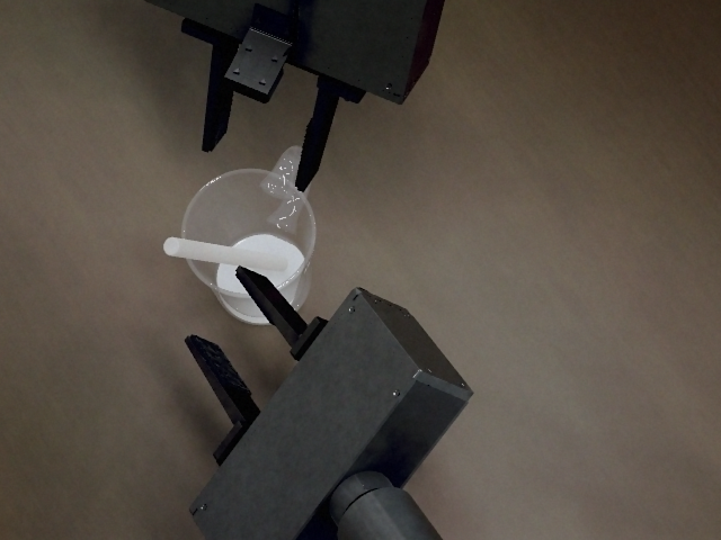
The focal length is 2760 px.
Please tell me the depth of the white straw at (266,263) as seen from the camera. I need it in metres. about 1.77 meters
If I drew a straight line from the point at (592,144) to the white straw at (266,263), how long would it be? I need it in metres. about 0.23 meters
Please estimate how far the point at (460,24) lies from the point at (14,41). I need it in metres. about 0.30 meters
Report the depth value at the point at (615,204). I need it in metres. about 1.81 meters
